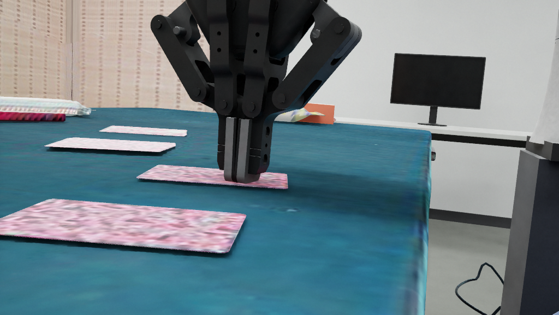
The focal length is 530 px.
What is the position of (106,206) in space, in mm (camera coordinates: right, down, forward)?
(-73, 21, 222)

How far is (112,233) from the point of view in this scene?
182 mm

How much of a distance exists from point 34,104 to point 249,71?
568 millimetres

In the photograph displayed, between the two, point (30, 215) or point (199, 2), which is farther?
point (199, 2)

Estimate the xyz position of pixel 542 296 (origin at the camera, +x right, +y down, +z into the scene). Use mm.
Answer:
(338, 178, 675)

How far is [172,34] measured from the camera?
30.9cm

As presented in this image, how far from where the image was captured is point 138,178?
29.7 cm

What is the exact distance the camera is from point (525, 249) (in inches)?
27.12

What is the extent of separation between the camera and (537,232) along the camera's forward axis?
67.0cm

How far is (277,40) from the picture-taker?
0.286 metres

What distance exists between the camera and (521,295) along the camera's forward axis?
0.684 m

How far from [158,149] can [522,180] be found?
21.69 inches

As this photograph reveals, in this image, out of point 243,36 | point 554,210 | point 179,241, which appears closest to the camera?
point 179,241

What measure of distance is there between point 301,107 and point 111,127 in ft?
1.240

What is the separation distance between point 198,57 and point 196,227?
0.150 m

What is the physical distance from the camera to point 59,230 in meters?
0.182

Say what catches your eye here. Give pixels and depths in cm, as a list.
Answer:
- pink strip [128, 146]: 43.6 cm
- pink card [164, 175]: 31.0 cm
- long dark red bar [30, 116]: 64.0 cm

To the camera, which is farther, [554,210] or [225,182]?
[554,210]
